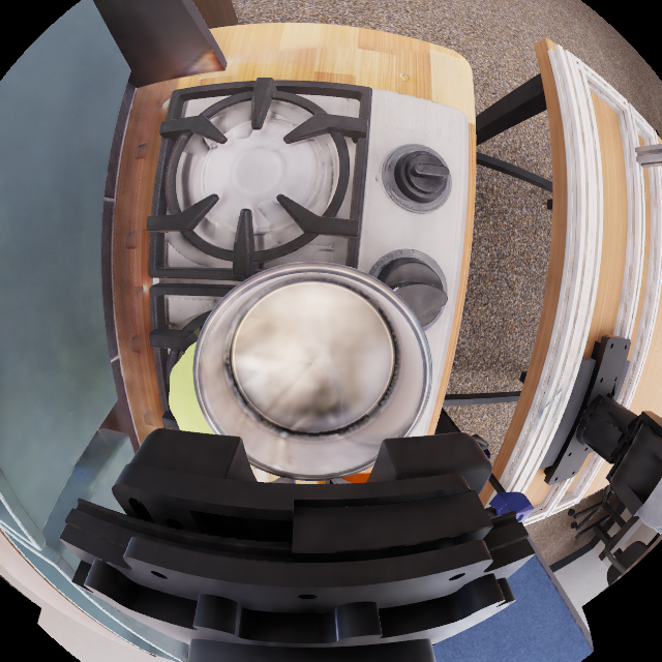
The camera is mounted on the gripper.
my fingertips and the stove knob seen at 429,171: how far apart? Roughly is fine. Spell it out. nineteen centimetres
